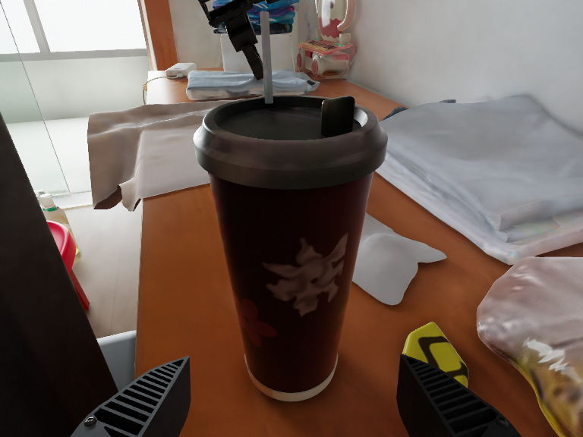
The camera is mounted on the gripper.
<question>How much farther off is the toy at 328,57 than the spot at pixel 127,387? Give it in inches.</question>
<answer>37.0</answer>
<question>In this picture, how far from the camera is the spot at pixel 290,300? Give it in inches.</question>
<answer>7.1</answer>
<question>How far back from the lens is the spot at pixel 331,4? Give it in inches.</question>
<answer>42.9</answer>
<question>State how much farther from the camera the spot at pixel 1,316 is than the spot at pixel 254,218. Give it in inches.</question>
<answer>4.6</answer>
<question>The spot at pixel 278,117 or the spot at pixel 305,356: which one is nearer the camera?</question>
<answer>spot at pixel 278,117</answer>
